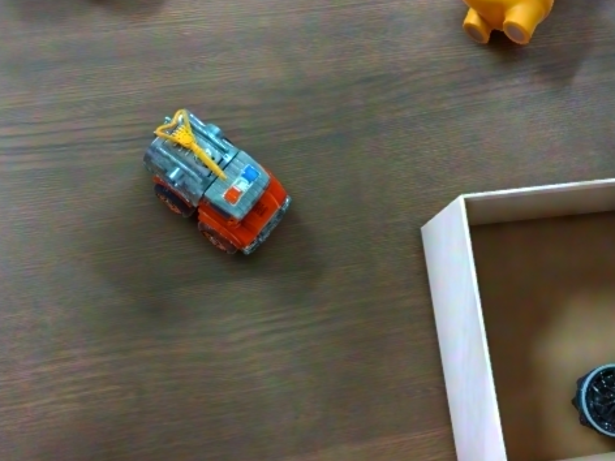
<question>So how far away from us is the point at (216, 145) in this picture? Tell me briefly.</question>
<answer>613 mm.</answer>
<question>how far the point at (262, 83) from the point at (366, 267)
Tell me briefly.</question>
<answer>Straight line: 162 mm.</answer>
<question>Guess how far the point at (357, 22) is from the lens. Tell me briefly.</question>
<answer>721 mm, roughly.</answer>
